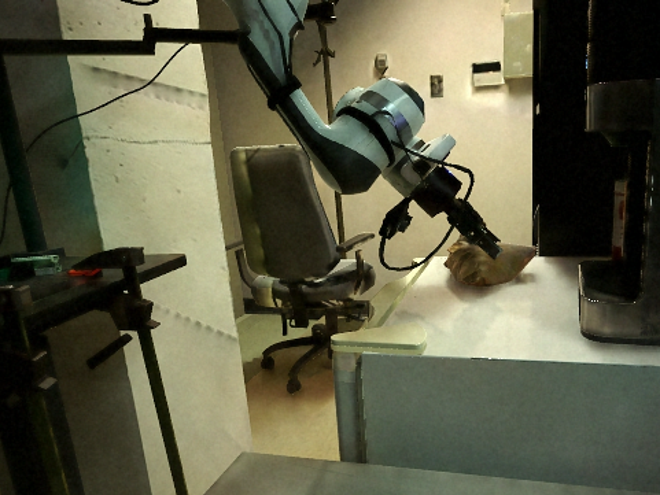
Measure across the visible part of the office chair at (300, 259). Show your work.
Real span: about 63.3 cm
Edges: (241, 277), (374, 237)
Span in pixels = sqrt((374 - 241)^2 + (277 - 237)^2) = 139 px
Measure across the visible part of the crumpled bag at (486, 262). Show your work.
Real span: about 12.9 cm
Edges: (447, 257), (522, 268)
Span in pixels = sqrt((522 - 447)^2 + (268 - 257)^2) = 76 px
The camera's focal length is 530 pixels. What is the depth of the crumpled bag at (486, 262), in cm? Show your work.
Depth = focal length * real span / span in pixels = 530 * 12.9 / 76 = 90.0 cm
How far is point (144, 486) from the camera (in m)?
1.306
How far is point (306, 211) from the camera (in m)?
1.977
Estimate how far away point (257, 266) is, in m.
2.159
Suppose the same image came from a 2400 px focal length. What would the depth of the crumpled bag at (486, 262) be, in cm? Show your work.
Depth = focal length * real span / span in pixels = 2400 * 12.9 / 76 = 407.4 cm
